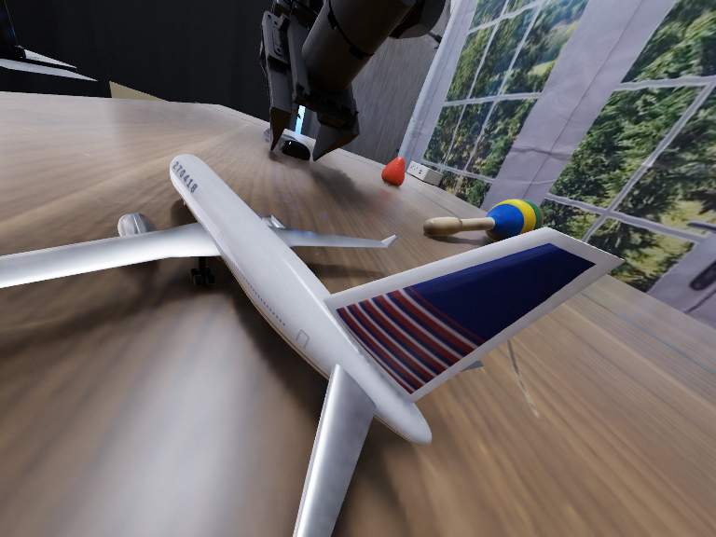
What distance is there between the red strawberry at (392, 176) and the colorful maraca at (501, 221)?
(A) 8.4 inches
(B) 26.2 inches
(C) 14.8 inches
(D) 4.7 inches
A
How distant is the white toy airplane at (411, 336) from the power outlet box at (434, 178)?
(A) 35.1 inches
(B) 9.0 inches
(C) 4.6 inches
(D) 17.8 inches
A
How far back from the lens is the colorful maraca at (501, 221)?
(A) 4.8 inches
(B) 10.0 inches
B
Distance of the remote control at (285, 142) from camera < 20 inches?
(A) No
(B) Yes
B
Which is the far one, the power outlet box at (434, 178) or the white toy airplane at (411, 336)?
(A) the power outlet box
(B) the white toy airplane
A
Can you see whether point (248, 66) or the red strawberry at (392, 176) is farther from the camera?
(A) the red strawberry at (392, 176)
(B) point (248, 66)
B
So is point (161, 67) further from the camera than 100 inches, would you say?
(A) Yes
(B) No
B
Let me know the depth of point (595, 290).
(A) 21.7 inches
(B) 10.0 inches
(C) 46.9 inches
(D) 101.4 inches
B
